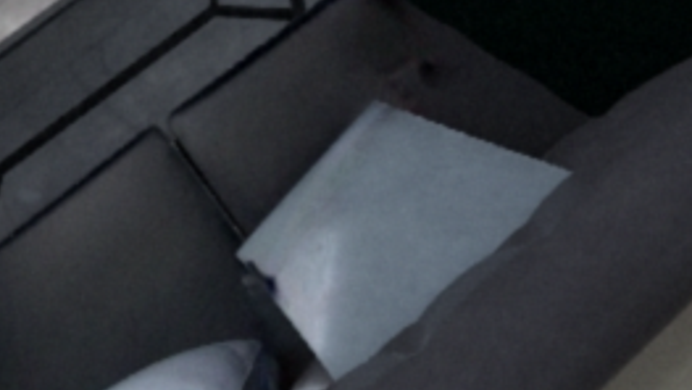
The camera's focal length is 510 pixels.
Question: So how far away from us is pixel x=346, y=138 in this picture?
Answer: Approx. 958 mm

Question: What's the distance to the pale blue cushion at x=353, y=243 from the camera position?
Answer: Approx. 775 mm

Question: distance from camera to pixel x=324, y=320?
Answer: Approx. 740 mm

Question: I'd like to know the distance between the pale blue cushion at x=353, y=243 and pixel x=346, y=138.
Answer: Approx. 247 mm

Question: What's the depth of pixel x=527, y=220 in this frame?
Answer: Approx. 720 mm

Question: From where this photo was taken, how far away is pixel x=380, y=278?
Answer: Approx. 728 mm

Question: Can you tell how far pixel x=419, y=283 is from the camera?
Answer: Approx. 707 mm

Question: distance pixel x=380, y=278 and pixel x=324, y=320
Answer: Approx. 92 mm

